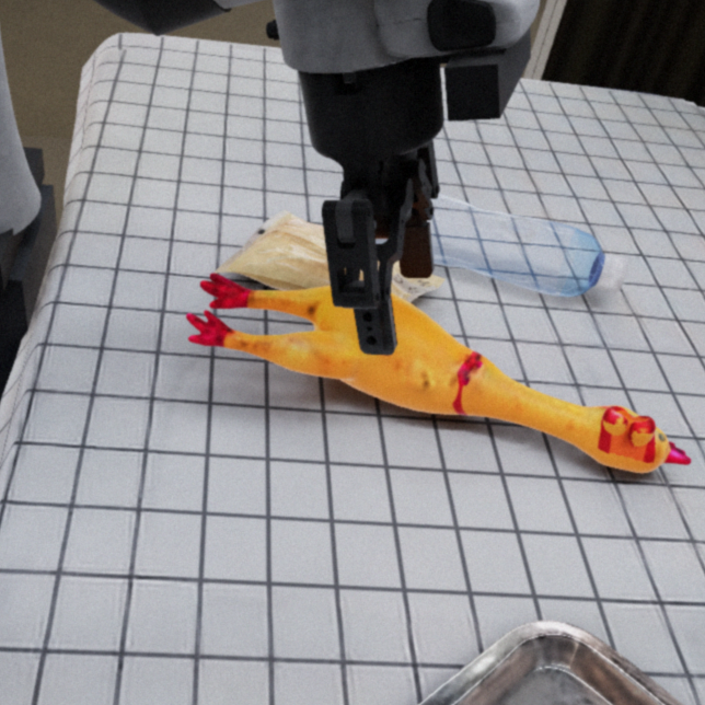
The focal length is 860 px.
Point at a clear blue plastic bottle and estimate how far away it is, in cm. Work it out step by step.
Location: (549, 256)
Opposite edges: (505, 281), (521, 215)
Size in the image = √((521 - 505)² + (281 - 215)²) = 68 px
Physical size ≈ 5.2 cm
Depth = focal length × physical size / size in the image = 860 × 5.2 / 68 = 65.8 cm
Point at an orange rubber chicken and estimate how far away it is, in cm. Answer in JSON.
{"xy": [455, 381], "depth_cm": 55.4}
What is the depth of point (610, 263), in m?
0.684
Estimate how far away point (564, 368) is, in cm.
65.0
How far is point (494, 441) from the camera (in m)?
0.583
